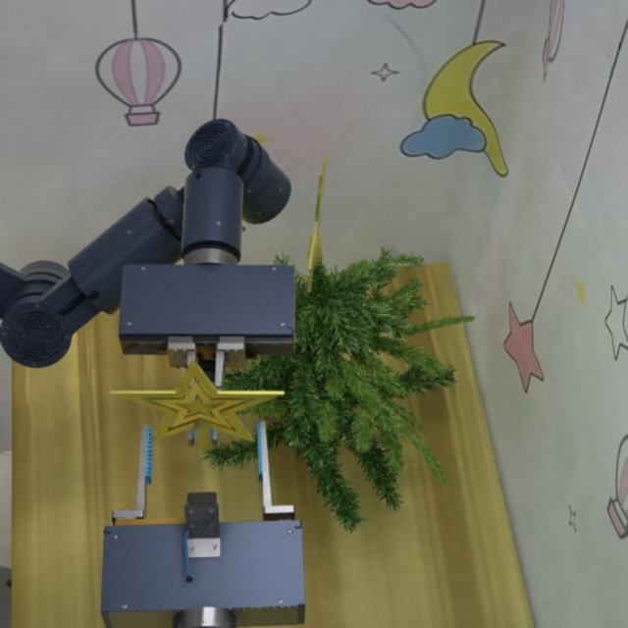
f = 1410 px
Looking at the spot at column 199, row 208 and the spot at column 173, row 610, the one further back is the spot at column 199, row 208.
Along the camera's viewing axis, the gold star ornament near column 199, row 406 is 3.9 feet out.
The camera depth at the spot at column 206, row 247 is 4.3 feet.
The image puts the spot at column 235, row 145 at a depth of 4.5 feet.
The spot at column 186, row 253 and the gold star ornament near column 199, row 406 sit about 0.7 feet from each other.
